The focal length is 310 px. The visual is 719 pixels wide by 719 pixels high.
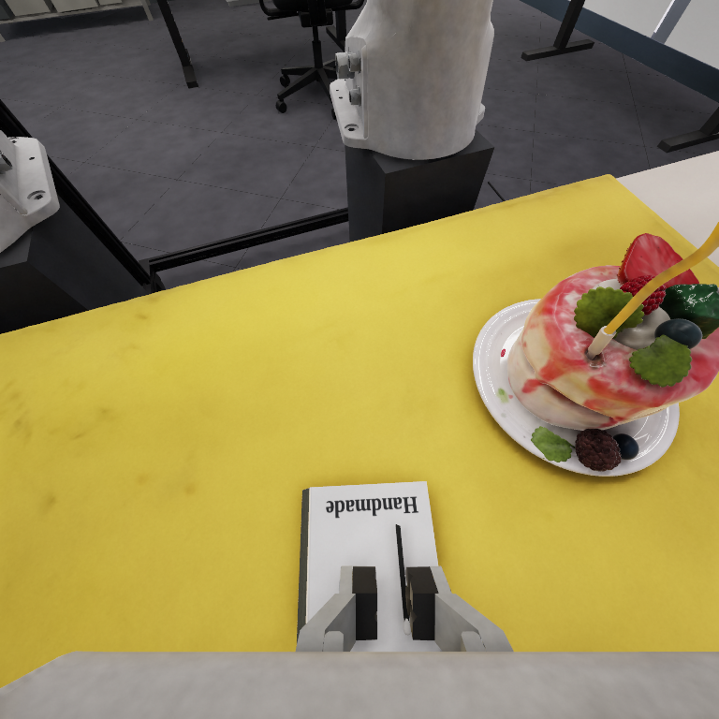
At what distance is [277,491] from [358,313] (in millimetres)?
138

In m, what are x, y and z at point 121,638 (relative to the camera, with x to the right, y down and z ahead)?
(-0.116, 0.136, 0.153)

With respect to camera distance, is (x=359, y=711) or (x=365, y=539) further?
(x=365, y=539)

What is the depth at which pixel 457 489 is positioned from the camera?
0.183 m

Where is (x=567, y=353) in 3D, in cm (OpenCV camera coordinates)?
(10.1, -0.3, 15.3)

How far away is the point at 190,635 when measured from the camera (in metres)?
0.153

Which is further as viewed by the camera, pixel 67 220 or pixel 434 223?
pixel 67 220

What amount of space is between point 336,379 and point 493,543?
0.434ft

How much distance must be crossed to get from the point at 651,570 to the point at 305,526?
0.596ft

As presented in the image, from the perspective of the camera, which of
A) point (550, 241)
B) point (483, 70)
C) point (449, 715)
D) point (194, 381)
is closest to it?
point (449, 715)

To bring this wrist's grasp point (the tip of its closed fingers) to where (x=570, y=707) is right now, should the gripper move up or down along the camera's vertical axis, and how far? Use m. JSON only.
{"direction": "up", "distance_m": 0.017}

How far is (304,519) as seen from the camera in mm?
171

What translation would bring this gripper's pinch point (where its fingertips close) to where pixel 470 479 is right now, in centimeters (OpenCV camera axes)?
(5.3, -2.3, 5.1)

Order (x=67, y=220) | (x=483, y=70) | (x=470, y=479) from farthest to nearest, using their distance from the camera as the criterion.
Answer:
1. (x=67, y=220)
2. (x=483, y=70)
3. (x=470, y=479)

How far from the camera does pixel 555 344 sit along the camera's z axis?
0.158 m

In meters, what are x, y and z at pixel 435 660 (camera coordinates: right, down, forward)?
(0.020, 0.078, 0.081)

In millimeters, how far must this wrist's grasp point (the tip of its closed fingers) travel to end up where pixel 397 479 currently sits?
58

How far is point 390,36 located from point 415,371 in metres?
0.310

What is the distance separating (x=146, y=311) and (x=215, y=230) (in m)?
1.445

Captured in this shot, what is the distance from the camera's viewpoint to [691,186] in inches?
13.85

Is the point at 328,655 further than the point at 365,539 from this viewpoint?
No

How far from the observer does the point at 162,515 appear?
0.586ft

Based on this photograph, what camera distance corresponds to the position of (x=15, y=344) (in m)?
0.235

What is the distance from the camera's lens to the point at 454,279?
260 millimetres

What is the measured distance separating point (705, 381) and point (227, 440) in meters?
0.249

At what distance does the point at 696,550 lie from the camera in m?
0.167

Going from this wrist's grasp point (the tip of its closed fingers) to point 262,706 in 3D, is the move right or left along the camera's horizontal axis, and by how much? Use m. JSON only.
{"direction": "left", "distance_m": 0.035}
